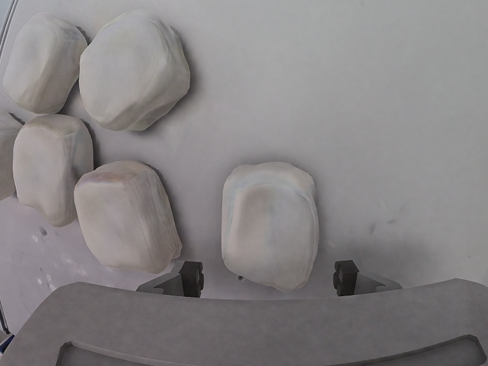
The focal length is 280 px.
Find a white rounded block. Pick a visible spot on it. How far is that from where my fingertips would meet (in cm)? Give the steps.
Where the fingertips would meet: at (268, 272), depth ≈ 15.5 cm
White rounded block: at (270, 238), depth ≈ 19.0 cm
Ahead = object depth − fingertip depth = 19.0 − 15.5 = 3.5 cm
Right of the fingertips ≈ 0.2 cm
Down from the fingertips ≈ -1.2 cm
Distance = √(ahead² + right² + down²) = √(3.5² + 0.2² + (-1.2)²) = 3.7 cm
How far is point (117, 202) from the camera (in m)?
0.18
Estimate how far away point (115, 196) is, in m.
0.17
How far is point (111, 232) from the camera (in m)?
0.18
